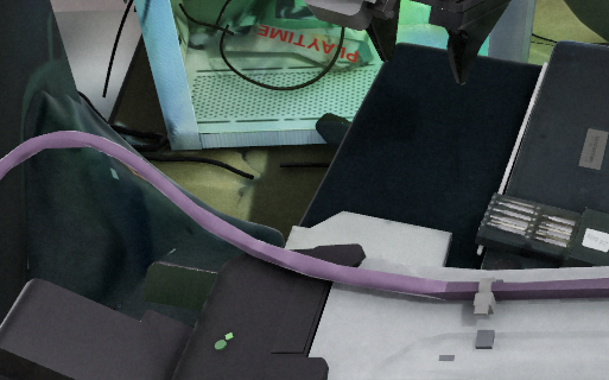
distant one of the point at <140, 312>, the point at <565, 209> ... the point at <140, 312>
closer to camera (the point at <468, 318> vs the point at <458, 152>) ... the point at <468, 318>
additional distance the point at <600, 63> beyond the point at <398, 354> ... 22.3 in
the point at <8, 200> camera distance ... 33.7 in
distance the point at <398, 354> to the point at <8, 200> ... 24.5 in
